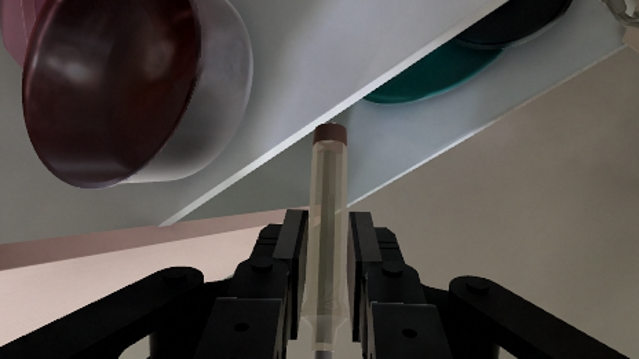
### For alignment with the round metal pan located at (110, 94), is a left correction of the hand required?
yes

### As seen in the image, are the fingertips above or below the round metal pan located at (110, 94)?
In the image, the fingertips are below the round metal pan located at (110, 94).

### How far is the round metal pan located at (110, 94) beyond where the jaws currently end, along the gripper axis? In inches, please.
Close to 9.9in.

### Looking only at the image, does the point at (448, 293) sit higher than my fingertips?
No.

